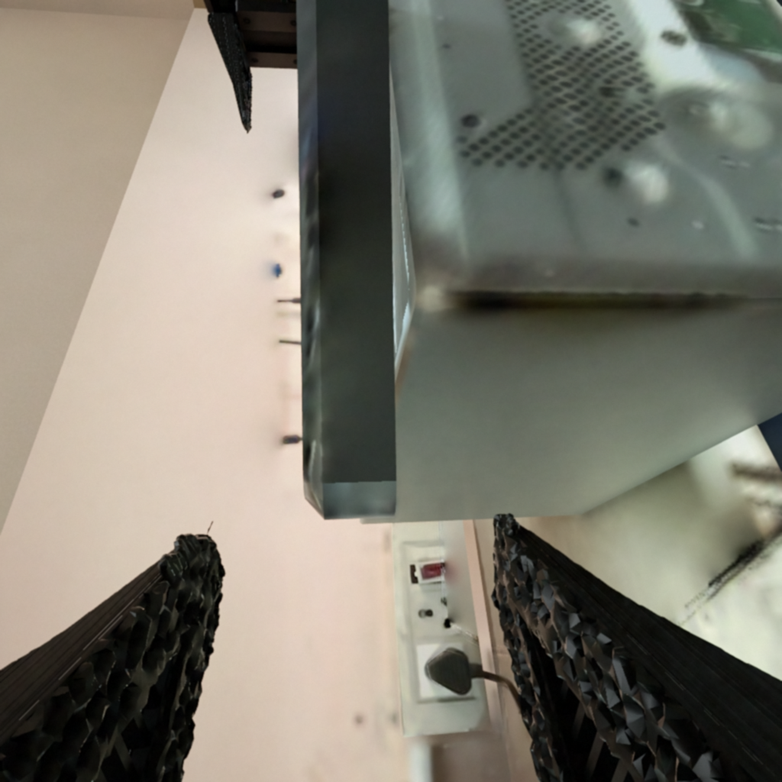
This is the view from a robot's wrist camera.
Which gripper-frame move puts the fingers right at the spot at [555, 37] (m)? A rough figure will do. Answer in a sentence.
To land the fingertips on the spot at [555, 37], translate the gripper 0.07 meters to the right, 0.11 meters up and 0.12 meters forward.
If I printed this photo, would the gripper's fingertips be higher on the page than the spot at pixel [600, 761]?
Yes.
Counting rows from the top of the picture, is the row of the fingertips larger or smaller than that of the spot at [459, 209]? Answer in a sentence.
The row number is larger for the fingertips.
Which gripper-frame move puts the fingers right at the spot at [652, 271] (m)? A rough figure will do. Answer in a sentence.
To land the fingertips on the spot at [652, 271], translate the gripper 0.07 meters to the right, 0.05 meters up and 0.03 meters forward.
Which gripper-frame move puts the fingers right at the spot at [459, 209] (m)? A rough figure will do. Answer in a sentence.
To land the fingertips on the spot at [459, 209], translate the gripper 0.03 meters to the right, 0.06 meters up and 0.05 meters forward.
